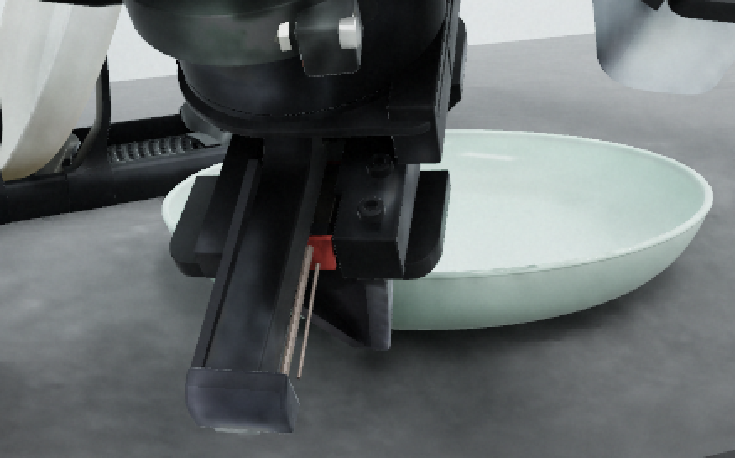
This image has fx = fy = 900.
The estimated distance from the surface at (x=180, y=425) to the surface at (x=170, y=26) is 11cm.
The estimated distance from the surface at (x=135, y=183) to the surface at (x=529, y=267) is 25cm.
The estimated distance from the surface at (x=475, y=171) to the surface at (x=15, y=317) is 22cm.
